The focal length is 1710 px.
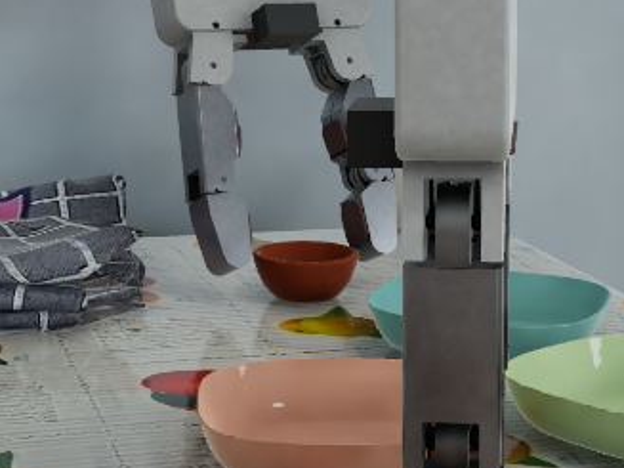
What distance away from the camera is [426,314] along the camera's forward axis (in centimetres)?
60.9

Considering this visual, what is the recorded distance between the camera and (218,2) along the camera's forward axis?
3.889ft

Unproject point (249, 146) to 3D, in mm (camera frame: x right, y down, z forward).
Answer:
(-57, -79, 1544)

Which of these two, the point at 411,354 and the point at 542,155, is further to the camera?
the point at 542,155

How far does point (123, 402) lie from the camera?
0.952 m

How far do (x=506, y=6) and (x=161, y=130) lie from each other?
96.3 cm

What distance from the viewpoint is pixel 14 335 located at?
1090 mm

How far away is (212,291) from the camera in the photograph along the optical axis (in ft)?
3.979

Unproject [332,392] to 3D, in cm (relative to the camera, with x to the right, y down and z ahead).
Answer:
(1.1, 8.5, 92.1)

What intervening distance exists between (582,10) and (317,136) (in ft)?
0.924

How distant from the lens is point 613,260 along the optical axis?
166.5 cm

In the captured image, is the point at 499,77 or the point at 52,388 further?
the point at 52,388

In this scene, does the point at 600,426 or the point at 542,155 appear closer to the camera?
the point at 600,426

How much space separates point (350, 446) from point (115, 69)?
0.777 m

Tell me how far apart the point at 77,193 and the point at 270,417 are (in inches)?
17.95

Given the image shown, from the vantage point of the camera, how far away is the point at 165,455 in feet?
2.835

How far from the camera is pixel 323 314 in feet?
3.776
